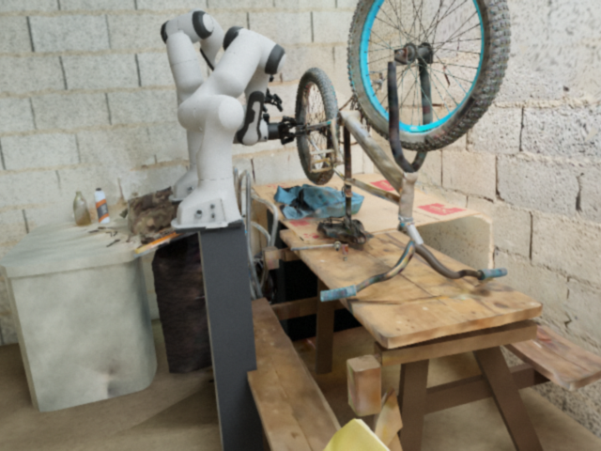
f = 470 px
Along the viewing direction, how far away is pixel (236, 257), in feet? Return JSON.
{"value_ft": 4.9}
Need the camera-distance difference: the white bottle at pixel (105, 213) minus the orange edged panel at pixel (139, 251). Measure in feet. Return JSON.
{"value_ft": 2.0}
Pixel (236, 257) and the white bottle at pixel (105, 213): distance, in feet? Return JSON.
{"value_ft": 4.7}
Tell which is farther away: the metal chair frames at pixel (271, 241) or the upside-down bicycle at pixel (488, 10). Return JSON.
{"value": "metal chair frames"}
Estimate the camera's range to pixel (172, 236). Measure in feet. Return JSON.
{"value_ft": 6.6}
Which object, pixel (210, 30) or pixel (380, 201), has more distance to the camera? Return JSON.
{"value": "pixel (380, 201)"}
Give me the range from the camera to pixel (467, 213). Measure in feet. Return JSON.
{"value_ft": 6.8}
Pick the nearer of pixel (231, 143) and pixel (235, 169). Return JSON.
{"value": "pixel (231, 143)"}
